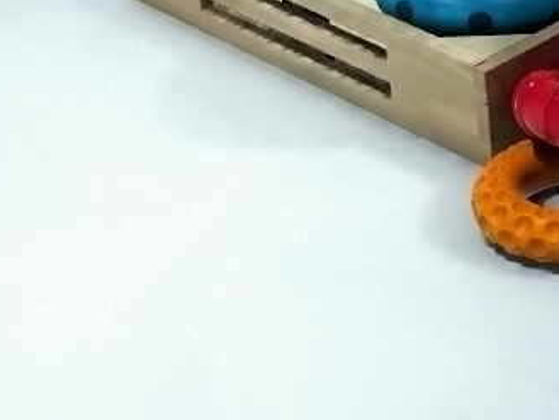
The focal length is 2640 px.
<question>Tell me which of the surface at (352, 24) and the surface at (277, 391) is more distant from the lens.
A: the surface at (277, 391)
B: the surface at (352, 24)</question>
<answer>B</answer>
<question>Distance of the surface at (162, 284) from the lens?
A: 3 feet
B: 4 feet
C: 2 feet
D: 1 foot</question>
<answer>B</answer>
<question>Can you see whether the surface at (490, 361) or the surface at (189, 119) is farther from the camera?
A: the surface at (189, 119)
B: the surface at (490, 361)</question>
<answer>A</answer>
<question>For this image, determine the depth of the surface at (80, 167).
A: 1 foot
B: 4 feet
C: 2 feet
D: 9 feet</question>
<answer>B</answer>
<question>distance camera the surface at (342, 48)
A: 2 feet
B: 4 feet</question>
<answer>B</answer>
